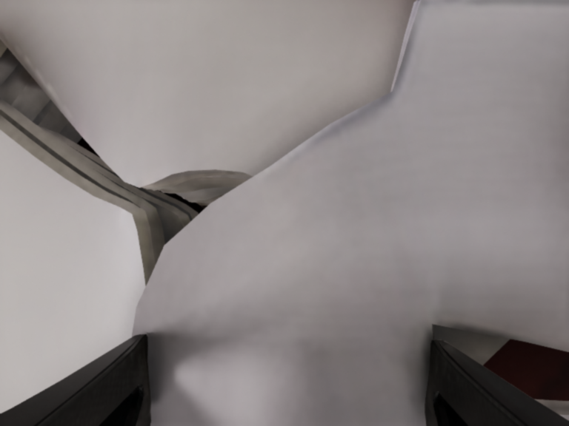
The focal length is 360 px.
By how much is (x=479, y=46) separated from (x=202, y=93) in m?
0.077

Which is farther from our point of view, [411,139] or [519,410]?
[411,139]

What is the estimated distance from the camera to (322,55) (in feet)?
0.352

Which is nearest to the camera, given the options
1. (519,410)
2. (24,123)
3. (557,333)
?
(519,410)

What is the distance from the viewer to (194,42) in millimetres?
108

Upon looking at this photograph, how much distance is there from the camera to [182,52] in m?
0.108

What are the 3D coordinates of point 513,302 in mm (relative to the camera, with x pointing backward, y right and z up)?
(-91, 59, -23)

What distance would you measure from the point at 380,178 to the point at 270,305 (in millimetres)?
43

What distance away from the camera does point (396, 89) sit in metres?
0.092

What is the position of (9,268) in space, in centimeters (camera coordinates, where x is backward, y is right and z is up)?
(-10.8, -8.4, -1.7)

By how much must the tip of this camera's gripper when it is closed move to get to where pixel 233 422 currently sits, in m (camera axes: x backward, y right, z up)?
(0.000, -0.014, -0.016)

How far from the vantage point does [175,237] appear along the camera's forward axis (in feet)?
0.304

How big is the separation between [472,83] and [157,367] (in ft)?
0.360

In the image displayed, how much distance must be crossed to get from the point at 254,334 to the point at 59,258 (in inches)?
2.56

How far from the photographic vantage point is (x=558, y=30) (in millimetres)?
91

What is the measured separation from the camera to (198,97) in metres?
0.108

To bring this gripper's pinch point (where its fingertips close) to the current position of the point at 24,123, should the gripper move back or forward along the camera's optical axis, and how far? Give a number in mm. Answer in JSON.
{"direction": "forward", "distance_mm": 27}

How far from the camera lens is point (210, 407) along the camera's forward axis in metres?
0.093

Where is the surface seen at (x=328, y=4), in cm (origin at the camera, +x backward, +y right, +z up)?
(-10.7, 1.3, 6.3)

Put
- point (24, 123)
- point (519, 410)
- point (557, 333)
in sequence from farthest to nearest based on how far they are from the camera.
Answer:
point (24, 123), point (557, 333), point (519, 410)

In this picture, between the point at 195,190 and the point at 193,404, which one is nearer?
the point at 193,404

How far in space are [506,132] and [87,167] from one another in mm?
131

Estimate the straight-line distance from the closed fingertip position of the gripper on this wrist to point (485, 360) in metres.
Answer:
0.062

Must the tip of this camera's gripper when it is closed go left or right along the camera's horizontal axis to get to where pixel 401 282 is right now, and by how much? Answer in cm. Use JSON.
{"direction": "right", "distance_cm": 3.0}

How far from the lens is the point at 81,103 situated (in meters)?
0.108

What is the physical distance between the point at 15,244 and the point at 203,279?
6.3 centimetres

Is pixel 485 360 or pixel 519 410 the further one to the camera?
pixel 485 360
